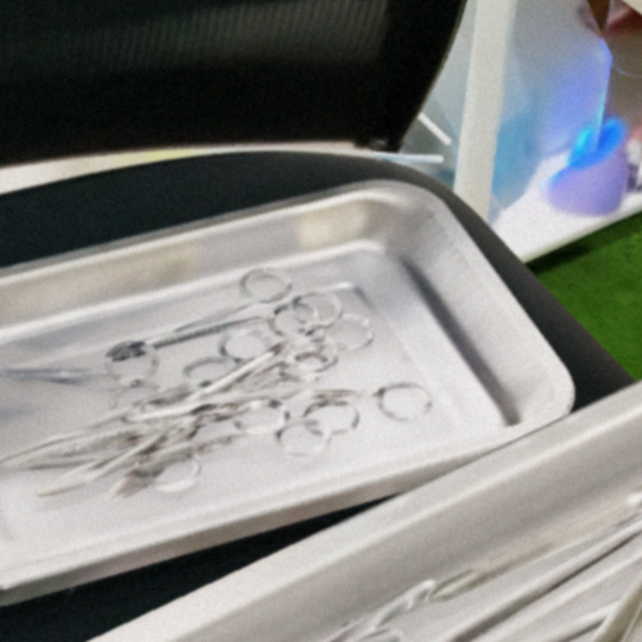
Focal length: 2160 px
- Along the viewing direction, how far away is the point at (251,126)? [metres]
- 1.259 m
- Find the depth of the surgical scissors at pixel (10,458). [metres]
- 1.016 m
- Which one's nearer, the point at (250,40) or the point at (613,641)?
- The point at (613,641)
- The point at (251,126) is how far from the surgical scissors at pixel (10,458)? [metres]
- 0.319 m
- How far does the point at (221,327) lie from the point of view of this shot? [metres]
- 1.098 m
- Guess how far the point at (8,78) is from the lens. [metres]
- 1.148 m
